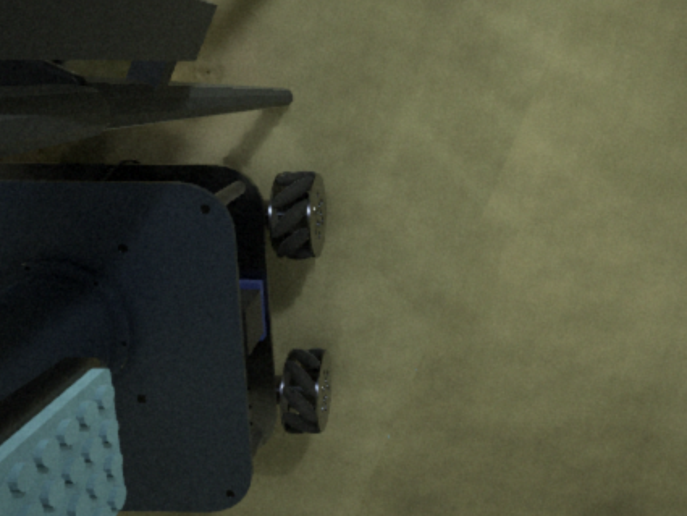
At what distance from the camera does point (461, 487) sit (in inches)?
46.27

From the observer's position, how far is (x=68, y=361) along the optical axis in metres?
0.089

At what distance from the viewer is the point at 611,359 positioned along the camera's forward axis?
3.415ft

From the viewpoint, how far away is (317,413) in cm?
98.7

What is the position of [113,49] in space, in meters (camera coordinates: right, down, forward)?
(-0.155, -0.146, 0.421)

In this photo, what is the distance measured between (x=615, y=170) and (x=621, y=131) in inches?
2.61

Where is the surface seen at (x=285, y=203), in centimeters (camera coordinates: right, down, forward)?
(-8.0, -8.6, 89.1)

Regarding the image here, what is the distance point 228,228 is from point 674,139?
2.381ft

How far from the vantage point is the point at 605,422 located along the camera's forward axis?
1.084 meters

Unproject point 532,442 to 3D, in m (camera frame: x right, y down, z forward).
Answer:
(0.372, 0.353, 1.120)

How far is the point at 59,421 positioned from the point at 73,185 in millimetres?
779

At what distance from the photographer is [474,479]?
1.165 m

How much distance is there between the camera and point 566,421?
3.593 feet

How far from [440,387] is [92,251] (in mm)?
639

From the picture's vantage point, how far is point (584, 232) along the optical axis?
0.972 m

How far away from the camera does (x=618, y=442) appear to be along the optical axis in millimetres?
1093
